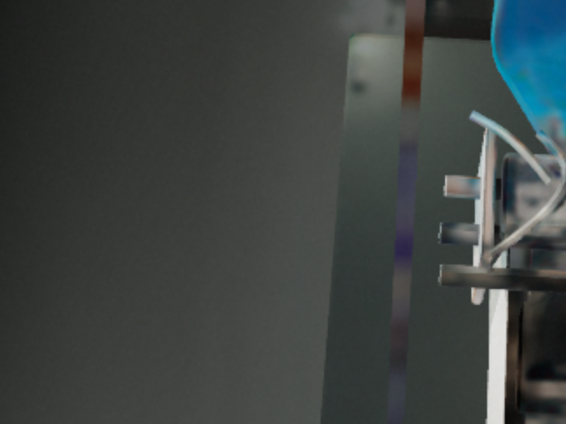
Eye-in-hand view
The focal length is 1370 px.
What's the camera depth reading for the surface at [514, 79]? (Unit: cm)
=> 194.2 cm
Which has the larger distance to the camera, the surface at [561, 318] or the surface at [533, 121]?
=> the surface at [533, 121]
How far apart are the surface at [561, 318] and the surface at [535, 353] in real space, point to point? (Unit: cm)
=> 3.9 cm
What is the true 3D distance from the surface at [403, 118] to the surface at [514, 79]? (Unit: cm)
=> 189.7 cm
